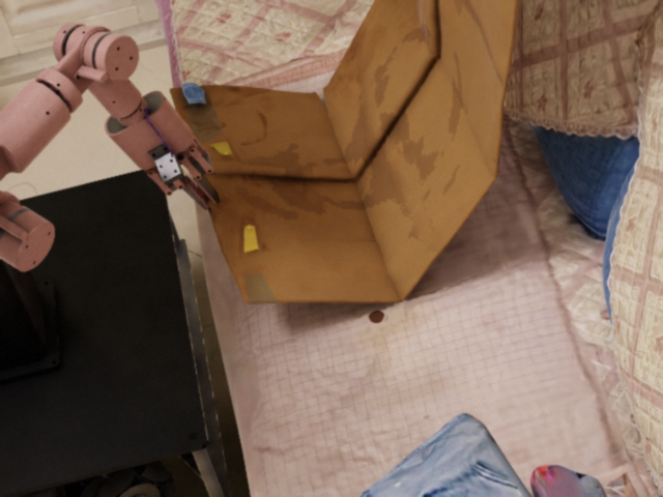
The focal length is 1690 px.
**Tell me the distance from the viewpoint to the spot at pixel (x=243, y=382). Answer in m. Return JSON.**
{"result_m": 2.33}

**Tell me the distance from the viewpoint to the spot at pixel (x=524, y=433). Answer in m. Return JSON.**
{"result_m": 2.17}

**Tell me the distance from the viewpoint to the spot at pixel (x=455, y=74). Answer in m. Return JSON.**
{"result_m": 2.28}

